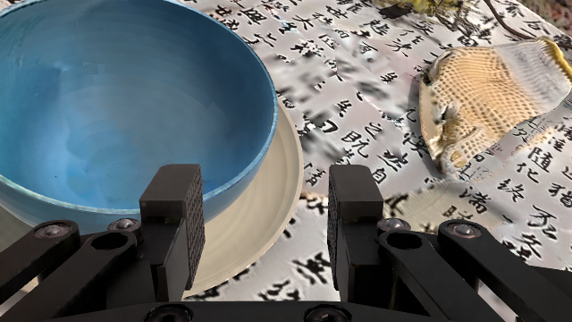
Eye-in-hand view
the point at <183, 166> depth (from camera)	10 cm.
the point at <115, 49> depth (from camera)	31 cm.
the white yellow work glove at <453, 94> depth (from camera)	41 cm.
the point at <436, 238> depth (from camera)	8 cm.
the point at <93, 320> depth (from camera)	5 cm.
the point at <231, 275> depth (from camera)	25 cm.
